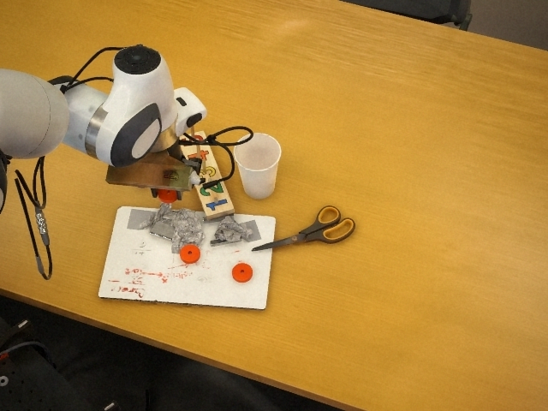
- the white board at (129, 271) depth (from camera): 1.82 m.
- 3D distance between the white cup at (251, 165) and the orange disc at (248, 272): 0.23 m.
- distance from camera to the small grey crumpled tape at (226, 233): 1.84 m.
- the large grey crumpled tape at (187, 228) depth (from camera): 1.86 m.
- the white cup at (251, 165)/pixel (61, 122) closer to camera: Pixel (61, 122).
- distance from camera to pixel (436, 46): 2.14 m.
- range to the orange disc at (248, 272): 1.80 m.
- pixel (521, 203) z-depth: 1.90 m.
